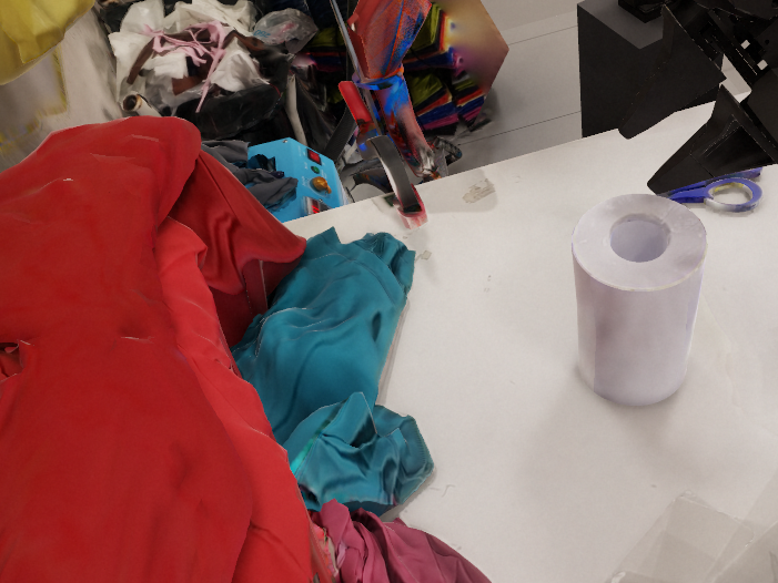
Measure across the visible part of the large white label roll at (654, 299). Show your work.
Actual span ~ 8.8 cm
Edge pixels: (576, 299), (699, 299)
Span in pixels = 699 - 576 = 123 px
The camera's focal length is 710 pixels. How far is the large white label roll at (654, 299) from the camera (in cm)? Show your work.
Distance = focal length * actual span / span in pixels = 710 * 8.8 / 123 = 50.8 cm
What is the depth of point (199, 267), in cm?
56.9
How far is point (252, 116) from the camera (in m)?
1.47
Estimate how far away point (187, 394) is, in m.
0.43
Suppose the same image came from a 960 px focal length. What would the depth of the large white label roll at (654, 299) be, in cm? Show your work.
Distance = focal length * actual span / span in pixels = 960 * 8.8 / 123 = 68.7 cm
